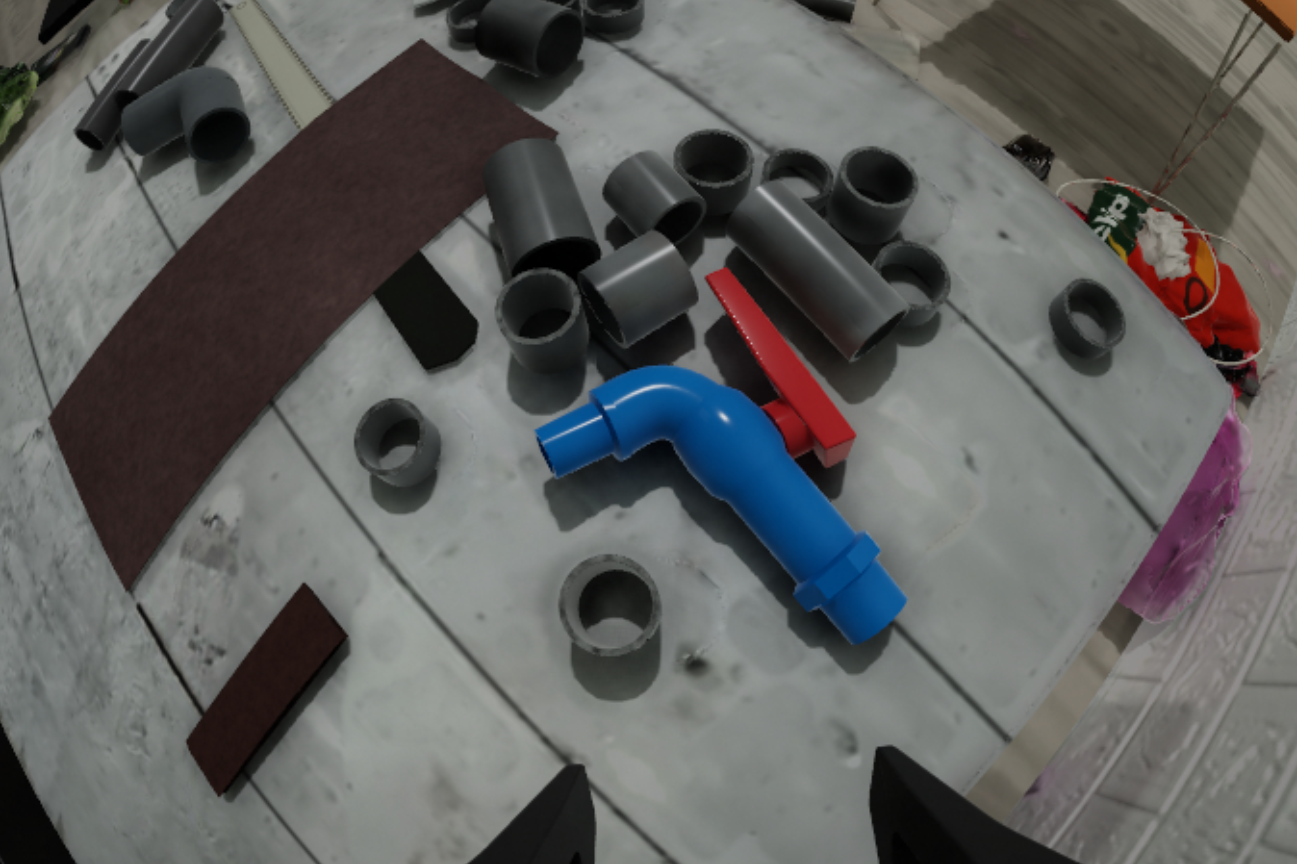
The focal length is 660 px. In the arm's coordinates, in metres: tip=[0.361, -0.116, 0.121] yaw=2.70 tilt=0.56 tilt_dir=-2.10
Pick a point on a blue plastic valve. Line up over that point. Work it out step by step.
Blue plastic valve: pixel (766, 482)
Spot straight below the gripper: (709, 725)
Offset right in the picture ≈ 0.017 m
Offset up in the picture ≈ 0.063 m
Picture right, in the arm's axes = (cos(yaw), sin(yaw)) = (cos(2.70), sin(2.70)) = (-0.904, 0.427)
Picture up, in the arm's axes = (-sin(yaw), cos(yaw)) = (-0.427, -0.904)
Move = offset right · picture right + offset up · picture up = 0.017 · (-0.904, 0.427) + 0.063 · (-0.427, -0.904) = (-0.042, -0.050) m
Target = tip + move = (0.361, -0.116) + (-0.042, -0.050) = (0.319, -0.166) m
Length of the move = √((-0.042)² + (-0.050)²) = 0.065 m
Already lined up (within 0.02 m)? 0.065 ≥ 0.02, so no
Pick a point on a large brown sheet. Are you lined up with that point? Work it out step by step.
Large brown sheet: pixel (285, 222)
Spot straight below the gripper: (709, 725)
Offset right in the picture ≈ -0.151 m
Offset up in the picture ≈ 0.180 m
Picture right, in the arm's axes = (cos(yaw), sin(yaw)) = (cos(2.70), sin(2.70)) = (-0.904, 0.427)
Picture up, in the arm's axes = (-sin(yaw), cos(yaw)) = (-0.427, -0.904)
Move = offset right · picture right + offset up · picture up = -0.151 · (-0.904, 0.427) + 0.180 · (-0.427, -0.904) = (0.060, -0.227) m
Target = tip + move = (0.361, -0.116) + (0.060, -0.227) = (0.421, -0.343) m
Length of the move = √(0.060² + (-0.227)²) = 0.235 m
Lined up (within 0.02 m)? 0.235 ≥ 0.02, so no
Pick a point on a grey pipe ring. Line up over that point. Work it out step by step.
Grey pipe ring: pixel (510, 306)
Spot straight below the gripper: (709, 725)
Offset right in the picture ≈ -0.053 m
Offset up in the picture ≈ 0.121 m
Picture right, in the arm's axes = (cos(yaw), sin(yaw)) = (cos(2.70), sin(2.70)) = (-0.904, 0.427)
Picture up, in the arm's axes = (-sin(yaw), cos(yaw)) = (-0.427, -0.904)
Move = offset right · picture right + offset up · picture up = -0.053 · (-0.904, 0.427) + 0.121 · (-0.427, -0.904) = (-0.004, -0.132) m
Target = tip + move = (0.361, -0.116) + (-0.004, -0.132) = (0.357, -0.248) m
Length of the move = √((-0.004)² + (-0.132)²) = 0.132 m
Already lined up (within 0.02 m)? 0.132 ≥ 0.02, so no
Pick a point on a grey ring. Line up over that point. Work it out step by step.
Grey ring: pixel (603, 560)
Spot straight below the gripper: (709, 725)
Offset right in the picture ≈ -0.026 m
Offset up in the picture ≈ 0.045 m
Picture right, in the arm's axes = (cos(yaw), sin(yaw)) = (cos(2.70), sin(2.70)) = (-0.904, 0.427)
Picture up, in the arm's axes = (-sin(yaw), cos(yaw)) = (-0.427, -0.904)
Move = offset right · picture right + offset up · picture up = -0.026 · (-0.904, 0.427) + 0.045 · (-0.427, -0.904) = (0.004, -0.052) m
Target = tip + move = (0.361, -0.116) + (0.004, -0.052) = (0.365, -0.168) m
Length of the move = √(0.004² + (-0.052)²) = 0.052 m
Already lined up (within 0.02 m)? 0.052 ≥ 0.02, so no
